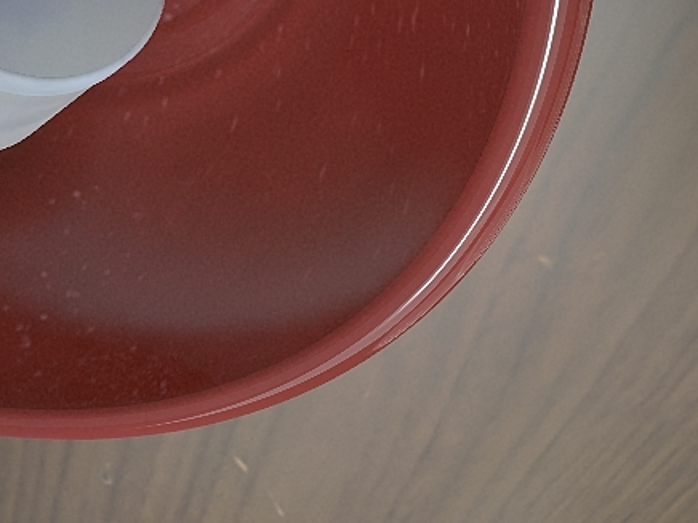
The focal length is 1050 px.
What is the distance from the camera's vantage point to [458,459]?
0.24 meters

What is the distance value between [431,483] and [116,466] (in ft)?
0.25

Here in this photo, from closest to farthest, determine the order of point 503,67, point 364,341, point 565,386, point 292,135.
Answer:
1. point 503,67
2. point 364,341
3. point 292,135
4. point 565,386

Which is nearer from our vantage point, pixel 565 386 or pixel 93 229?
pixel 93 229

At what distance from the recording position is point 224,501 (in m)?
0.26

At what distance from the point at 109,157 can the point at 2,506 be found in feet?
0.43

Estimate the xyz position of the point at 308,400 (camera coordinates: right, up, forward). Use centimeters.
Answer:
(-0.9, -3.1, 23.1)

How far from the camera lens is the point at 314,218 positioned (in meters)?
0.15

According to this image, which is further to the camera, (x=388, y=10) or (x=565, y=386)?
(x=565, y=386)

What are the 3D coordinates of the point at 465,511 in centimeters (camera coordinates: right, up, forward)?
(2.8, -6.0, 24.9)

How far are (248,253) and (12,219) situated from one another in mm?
45

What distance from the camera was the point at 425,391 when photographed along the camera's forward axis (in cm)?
22.5

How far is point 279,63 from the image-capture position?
6.64 inches

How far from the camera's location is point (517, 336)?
0.693ft

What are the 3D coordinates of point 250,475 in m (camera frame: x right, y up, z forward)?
(-0.024, -0.051, 0.251)

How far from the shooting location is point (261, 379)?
0.15 meters

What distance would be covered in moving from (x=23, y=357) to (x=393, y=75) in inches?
2.90

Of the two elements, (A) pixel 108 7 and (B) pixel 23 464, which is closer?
(A) pixel 108 7

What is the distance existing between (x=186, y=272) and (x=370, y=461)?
0.304 ft

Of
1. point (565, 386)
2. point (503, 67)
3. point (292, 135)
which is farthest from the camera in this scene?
point (565, 386)

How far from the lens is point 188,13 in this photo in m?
0.17

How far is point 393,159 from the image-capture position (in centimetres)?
14.3
